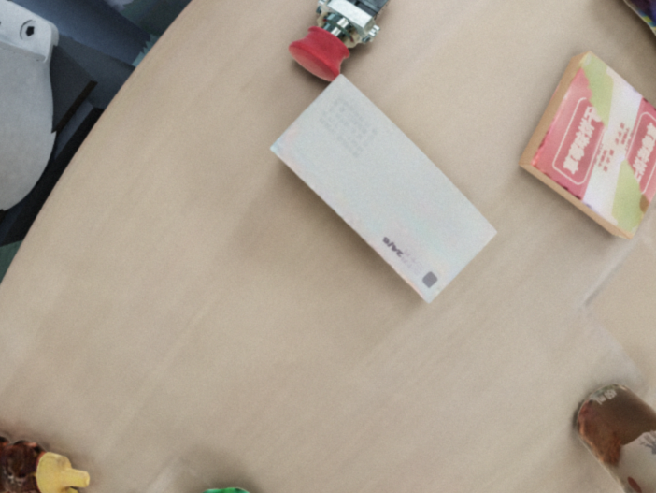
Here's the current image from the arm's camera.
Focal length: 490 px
### Give the depth of the brown drink bottle near 622,442 relative to the camera. A rough figure will do.
11 inches

### Compare the white box near 367,152 with the surface at 403,6: which one is closer to the camera?
the white box near 367,152

### Estimate how far from the lens the surface at 372,133 is. A rough figure will do.
10 inches

### How far does the surface at 648,149 lie from the point of view of this shot? A rough figure will do.
12 inches

### Estimate depth: the surface at 594,106. A rough figure will do.
11 inches

### Seen from the camera, which is farther off, the surface at 240,485 or the surface at 61,78?
the surface at 240,485

### What depth would a depth sensor at the camera report for the surface at 272,361? A rough figure will do.
14 inches

### what is distance between the brown drink bottle near 622,442 and the white box near 367,152
A rough figure will do.
10 inches

